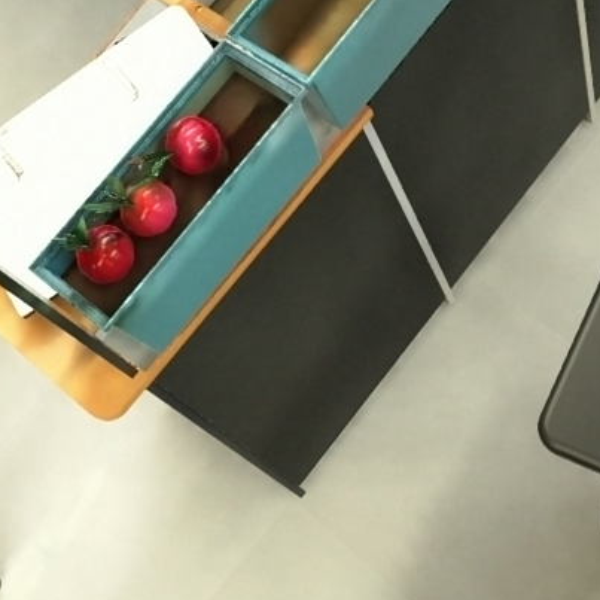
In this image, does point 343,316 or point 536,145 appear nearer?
point 343,316

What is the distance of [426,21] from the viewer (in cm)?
113.0

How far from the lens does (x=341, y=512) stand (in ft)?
5.433

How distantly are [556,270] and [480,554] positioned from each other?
401 millimetres

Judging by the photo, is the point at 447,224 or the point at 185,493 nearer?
the point at 447,224

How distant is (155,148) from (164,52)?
19.9 cm

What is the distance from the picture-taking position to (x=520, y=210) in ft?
5.680

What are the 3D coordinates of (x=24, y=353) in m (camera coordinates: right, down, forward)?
(-0.268, 0.052, 1.200)

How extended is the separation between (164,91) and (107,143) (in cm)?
7.6

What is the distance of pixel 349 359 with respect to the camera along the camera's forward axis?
153.5cm

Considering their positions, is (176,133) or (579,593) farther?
(579,593)

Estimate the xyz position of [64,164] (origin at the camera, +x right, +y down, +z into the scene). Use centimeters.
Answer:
(-23.3, -13.4, 121.1)

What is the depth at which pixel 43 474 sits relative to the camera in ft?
5.893

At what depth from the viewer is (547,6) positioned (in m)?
1.402

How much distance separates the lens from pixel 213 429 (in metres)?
1.344

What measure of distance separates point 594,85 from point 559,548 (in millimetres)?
624

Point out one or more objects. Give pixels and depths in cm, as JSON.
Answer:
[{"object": "radish", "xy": [109, 262], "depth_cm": 101.5}]

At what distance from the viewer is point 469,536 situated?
1599 mm
